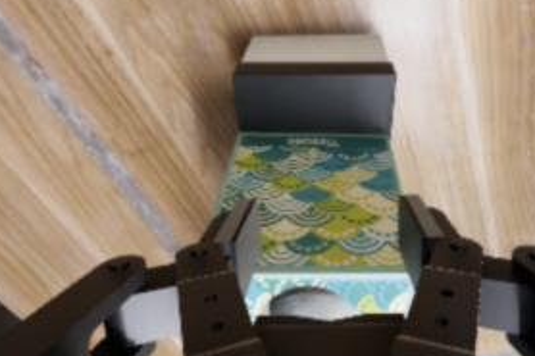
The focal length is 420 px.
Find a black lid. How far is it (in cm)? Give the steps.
Location: (324, 102)
Opposite edges: (234, 101), (394, 101)
Size in the image = 394 - 234 = 160 px
Actual size: about 11.3 cm
Depth = focal length * actual size / size in the image = 420 * 11.3 / 160 = 29.7 cm
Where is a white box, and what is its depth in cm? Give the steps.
Location: (339, 47)
Opposite edges: (246, 48), (384, 48)
Size in the image = 384 - 246 = 138 px
Actual size: about 10.8 cm
Depth = focal length * actual size / size in the image = 420 * 10.8 / 138 = 32.9 cm
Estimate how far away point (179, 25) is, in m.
0.35
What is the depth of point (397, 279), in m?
0.21
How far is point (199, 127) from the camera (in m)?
0.41
